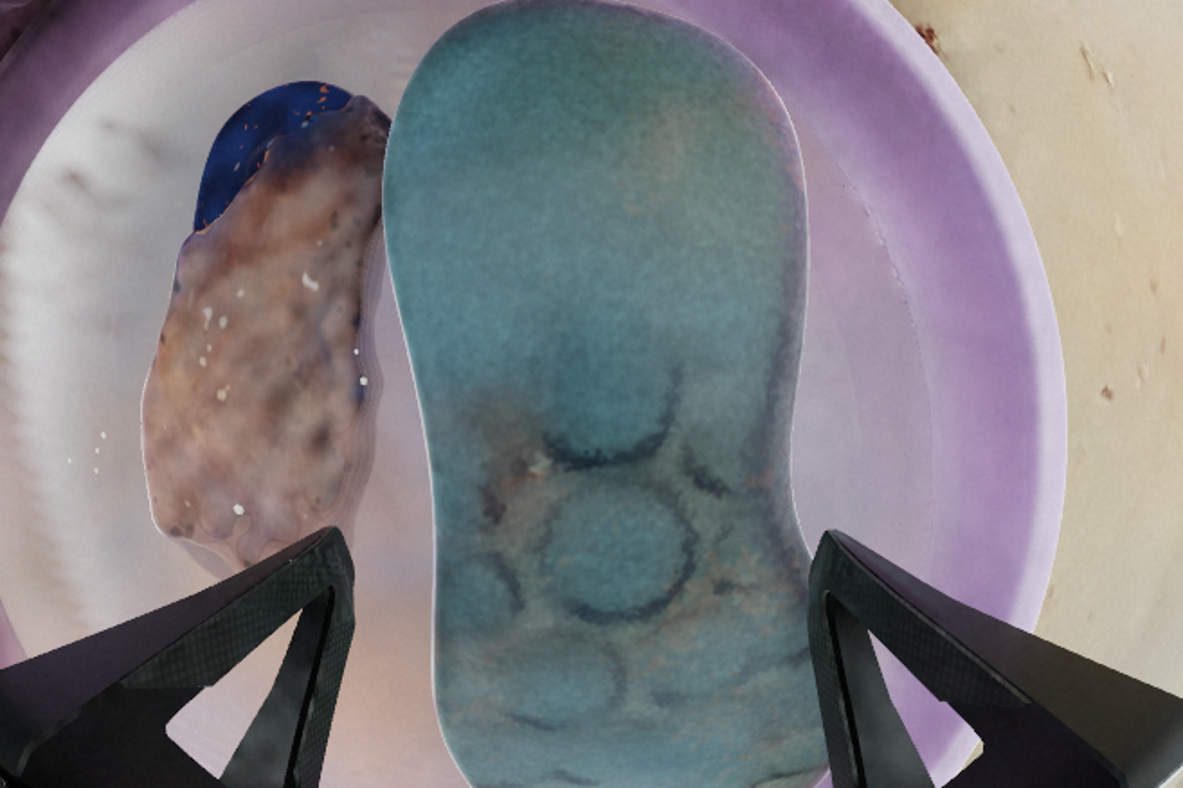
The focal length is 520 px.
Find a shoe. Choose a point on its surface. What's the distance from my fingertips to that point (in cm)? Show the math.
Where the fingertips would meet: pixel (575, 567), depth ~ 9.6 cm
Shoe: pixel (627, 418), depth ~ 10.5 cm
Forward = object depth - fingertip depth = 10.5 - 9.6 = 0.9 cm
Right of the fingertips ~ 1.1 cm
Down from the fingertips ~ -2.8 cm
Straight-line distance = sqrt(forward**2 + right**2 + down**2) = sqrt(0.9**2 + 1.1**2 + (-2.8)**2) = 3.1 cm
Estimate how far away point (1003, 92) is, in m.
0.27
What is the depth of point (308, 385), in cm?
13.2
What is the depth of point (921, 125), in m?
0.11
